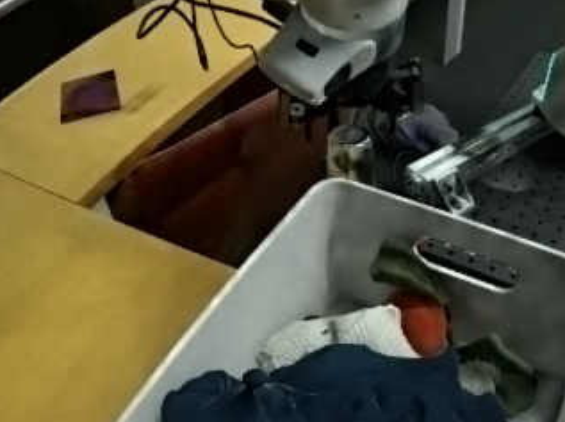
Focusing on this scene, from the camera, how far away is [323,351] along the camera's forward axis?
0.421m

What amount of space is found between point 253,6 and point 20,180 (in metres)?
0.684

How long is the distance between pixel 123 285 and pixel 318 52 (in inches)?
15.33

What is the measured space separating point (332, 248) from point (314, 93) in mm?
184

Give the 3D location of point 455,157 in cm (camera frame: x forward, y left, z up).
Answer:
(66.0, -21.3, 6.8)

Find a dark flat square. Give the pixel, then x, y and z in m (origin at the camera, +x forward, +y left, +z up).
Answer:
(90,93), at (1.031, 0.383, 0.228)

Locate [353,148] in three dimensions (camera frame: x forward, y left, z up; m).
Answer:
(0.631, -0.081, 0.072)

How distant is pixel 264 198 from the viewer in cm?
105.3

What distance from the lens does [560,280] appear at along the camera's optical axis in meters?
0.412

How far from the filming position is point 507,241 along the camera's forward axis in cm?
42.4

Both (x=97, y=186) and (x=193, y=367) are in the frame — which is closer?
(x=193, y=367)

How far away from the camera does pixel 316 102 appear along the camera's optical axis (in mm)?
427

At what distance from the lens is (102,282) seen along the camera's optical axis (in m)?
0.671

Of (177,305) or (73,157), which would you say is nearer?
(177,305)

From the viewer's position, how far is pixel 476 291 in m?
0.479

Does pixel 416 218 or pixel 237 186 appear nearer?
pixel 416 218

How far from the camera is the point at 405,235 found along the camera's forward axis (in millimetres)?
491

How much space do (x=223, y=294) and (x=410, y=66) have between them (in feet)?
0.939
